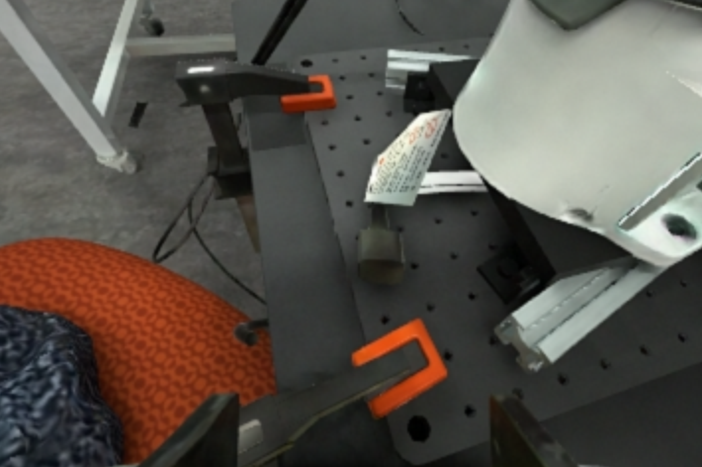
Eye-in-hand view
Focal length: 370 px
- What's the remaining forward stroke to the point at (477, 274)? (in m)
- 0.107 m
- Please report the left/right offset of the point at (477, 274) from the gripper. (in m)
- 0.062 m to the right
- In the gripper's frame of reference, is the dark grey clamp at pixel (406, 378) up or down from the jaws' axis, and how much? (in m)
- 0.014 m down
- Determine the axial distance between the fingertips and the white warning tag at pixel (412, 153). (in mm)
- 79 mm
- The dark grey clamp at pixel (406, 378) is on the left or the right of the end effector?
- right
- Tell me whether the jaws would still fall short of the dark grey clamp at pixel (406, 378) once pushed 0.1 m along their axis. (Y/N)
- N
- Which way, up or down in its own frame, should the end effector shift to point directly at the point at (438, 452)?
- down
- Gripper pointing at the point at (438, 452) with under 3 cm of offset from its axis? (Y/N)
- N
